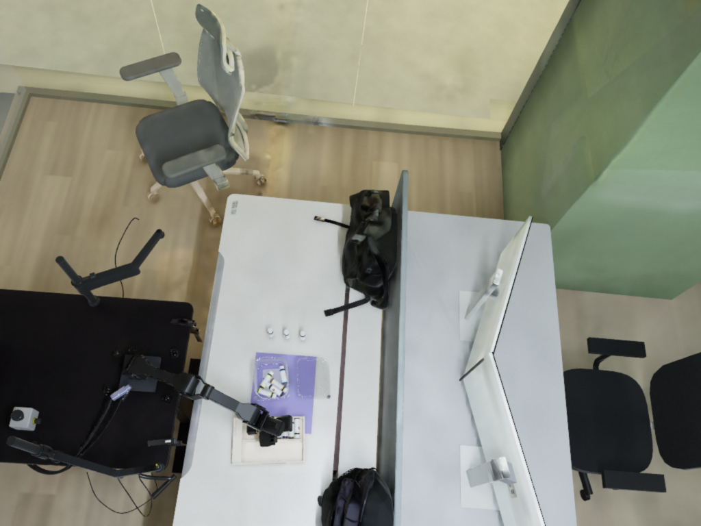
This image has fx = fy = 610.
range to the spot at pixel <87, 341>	2.53m
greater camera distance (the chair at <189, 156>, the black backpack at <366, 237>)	the chair
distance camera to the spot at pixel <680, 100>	2.12m
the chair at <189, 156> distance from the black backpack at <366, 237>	1.10m
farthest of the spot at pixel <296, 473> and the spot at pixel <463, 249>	the spot at pixel <463, 249>
